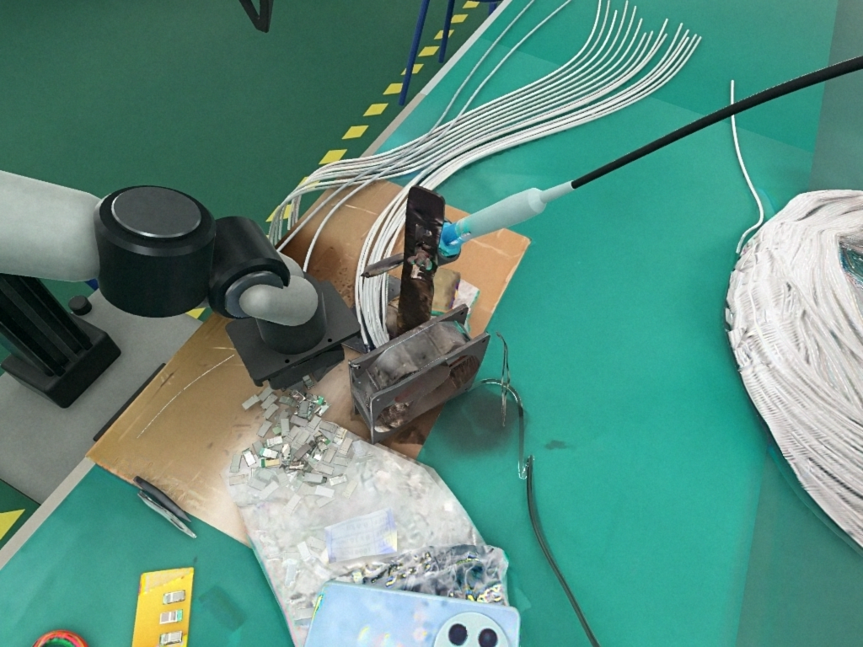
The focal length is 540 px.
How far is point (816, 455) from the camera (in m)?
0.531
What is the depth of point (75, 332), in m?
1.041
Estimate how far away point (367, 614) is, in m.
0.430
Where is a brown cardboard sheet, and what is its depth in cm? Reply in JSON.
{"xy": [182, 434], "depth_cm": 52.2}
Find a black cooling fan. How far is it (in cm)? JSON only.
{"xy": [404, 371], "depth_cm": 44.8}
